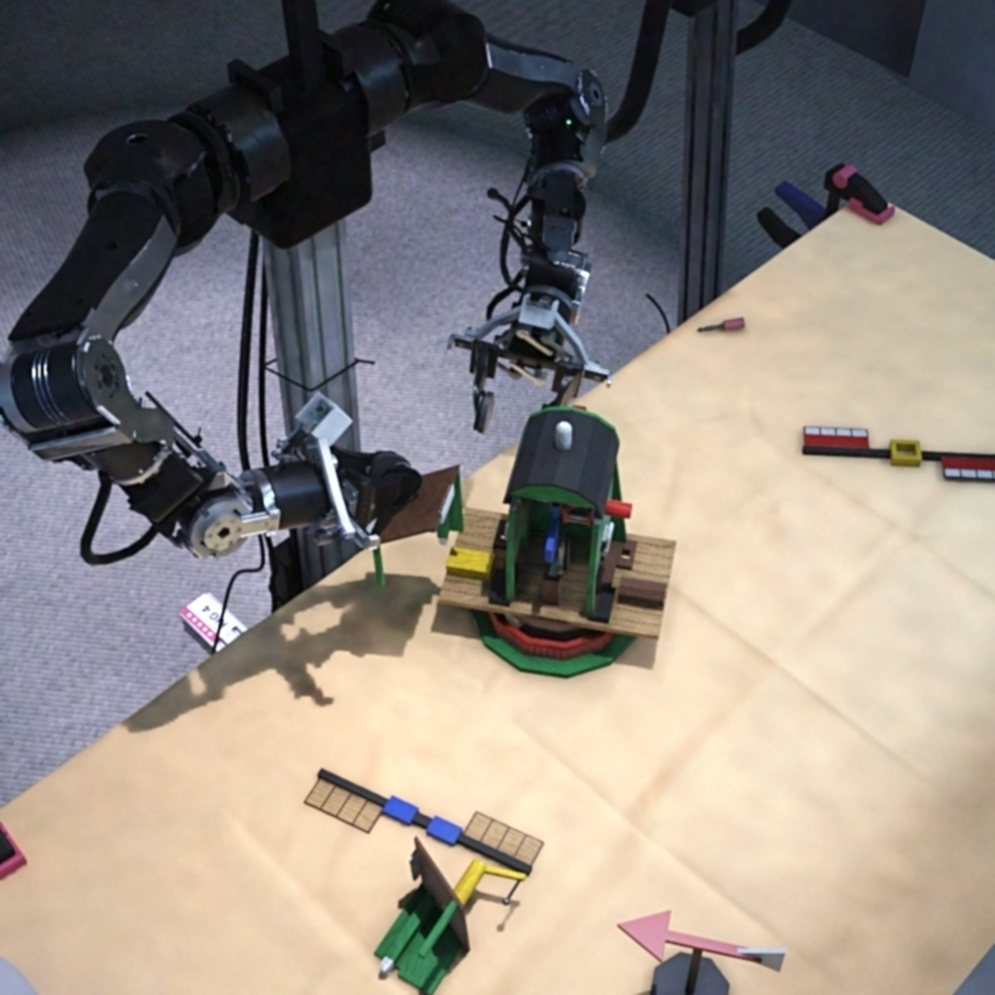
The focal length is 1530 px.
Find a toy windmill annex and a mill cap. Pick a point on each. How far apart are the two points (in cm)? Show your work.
Toy windmill annex: at (425, 933), depth ≈ 132.5 cm
Mill cap: at (550, 455), depth ≈ 137.0 cm
Offset in the image plane ≈ 42.8 cm
Depth offset = 137.0 − 132.5 = 4.5 cm
Straight-line distance = √(offset in the image plane² + depth offset²) = √(42.8² + 4.5²) = 43.0 cm
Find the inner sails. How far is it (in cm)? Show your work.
Pixel: (362, 815)
Edges: (310, 791), (538, 855)
Size in the image = √((538 − 310)² + (855 − 791)²) = 237 px
True size ≈ 22.0 cm
Depth = focal length × true size / size in the image = 1530 × 22.0 / 237 = 142.0 cm
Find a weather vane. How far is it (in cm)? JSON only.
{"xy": [689, 980], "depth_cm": 126.4}
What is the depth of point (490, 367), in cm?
155.0
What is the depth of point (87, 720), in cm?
230.6
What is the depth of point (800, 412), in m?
1.714
